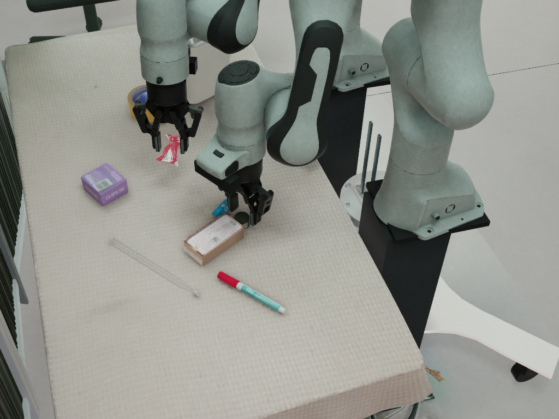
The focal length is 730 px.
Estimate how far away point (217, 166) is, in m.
1.27
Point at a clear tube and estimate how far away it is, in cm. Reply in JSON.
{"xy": [160, 269], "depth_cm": 136.3}
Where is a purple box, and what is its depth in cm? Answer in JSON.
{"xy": [108, 179], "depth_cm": 150.0}
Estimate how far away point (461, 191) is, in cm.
143.1
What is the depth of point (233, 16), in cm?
126.9
